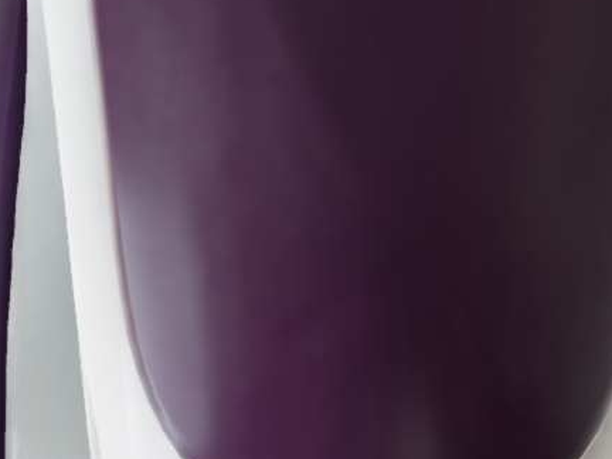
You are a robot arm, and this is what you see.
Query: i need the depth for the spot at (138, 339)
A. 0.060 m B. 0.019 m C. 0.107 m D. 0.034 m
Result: A
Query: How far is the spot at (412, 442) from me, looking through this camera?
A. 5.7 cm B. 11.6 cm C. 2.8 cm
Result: A
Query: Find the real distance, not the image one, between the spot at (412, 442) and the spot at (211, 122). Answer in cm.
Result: 1.8 cm.
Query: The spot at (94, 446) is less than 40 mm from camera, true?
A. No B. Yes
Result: A
